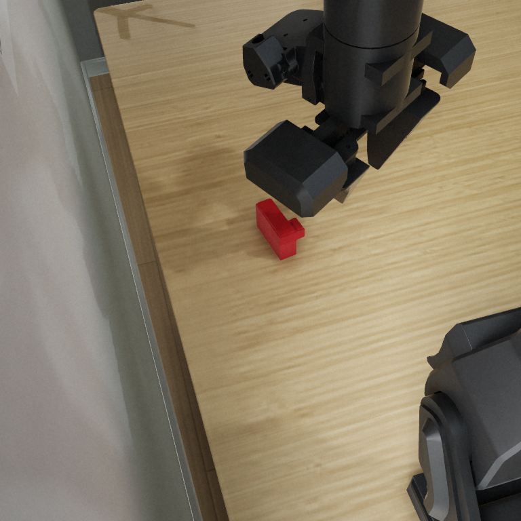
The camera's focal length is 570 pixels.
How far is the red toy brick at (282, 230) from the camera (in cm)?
51.3
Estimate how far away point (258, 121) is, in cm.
63.8
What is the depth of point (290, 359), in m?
0.441
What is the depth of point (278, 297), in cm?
47.9
